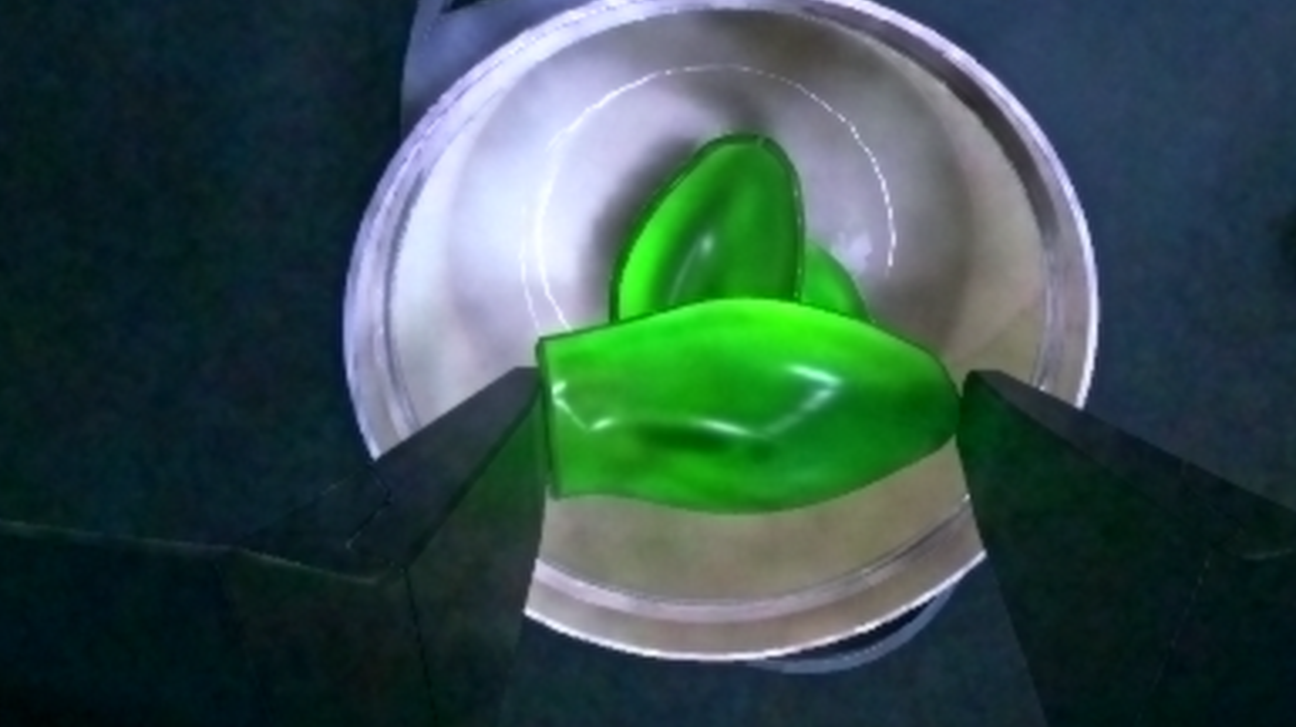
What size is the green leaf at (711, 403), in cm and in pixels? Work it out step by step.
Physical size ≈ 5.2 cm
Edges: (541, 403), (958, 403)
Apparent size = 958 - 541 = 417 px
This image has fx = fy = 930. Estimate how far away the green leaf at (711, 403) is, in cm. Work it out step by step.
Depth = focal length × physical size / apparent size = 930 × 5.2 / 417 = 11.6 cm
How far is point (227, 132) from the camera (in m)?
0.180
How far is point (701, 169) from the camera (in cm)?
16.5
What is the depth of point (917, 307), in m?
0.190
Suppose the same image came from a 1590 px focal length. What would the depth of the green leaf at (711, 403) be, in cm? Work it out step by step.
Depth = focal length × physical size / apparent size = 1590 × 5.2 / 417 = 19.8 cm
